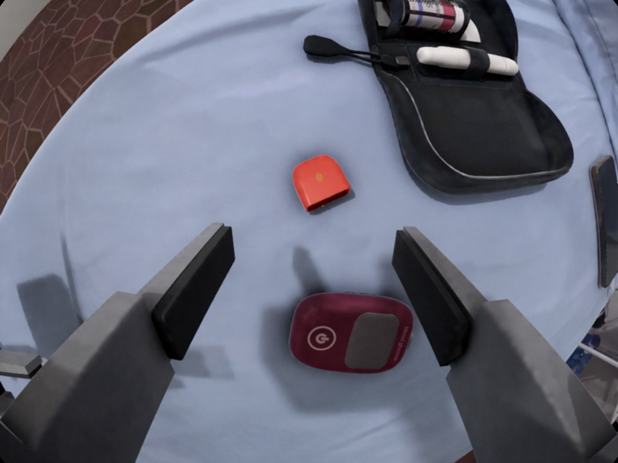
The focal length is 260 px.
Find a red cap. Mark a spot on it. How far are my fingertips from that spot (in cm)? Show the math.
Where the fingertips would meet: pixel (313, 245), depth: about 8.3 cm
Red cap: pixel (328, 182), depth: about 13.8 cm
Ahead = object depth - fingertip depth = 13.8 - 8.3 = 5.5 cm
Right of the fingertips: about 0.9 cm
Down from the fingertips: about -3.0 cm
Straight-line distance = sqrt(ahead^2 + right^2 + down^2) = sqrt(5.5^2 + 0.9^2 + (-3.0)^2) = 6.3 cm
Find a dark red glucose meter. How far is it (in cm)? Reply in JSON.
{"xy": [376, 333], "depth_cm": 14.9}
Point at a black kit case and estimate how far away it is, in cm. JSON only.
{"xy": [442, 110], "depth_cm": 14.8}
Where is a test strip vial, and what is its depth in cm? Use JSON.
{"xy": [440, 21], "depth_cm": 12.5}
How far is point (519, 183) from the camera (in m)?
0.126
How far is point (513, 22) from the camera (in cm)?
12.7
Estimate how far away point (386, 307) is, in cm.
14.9
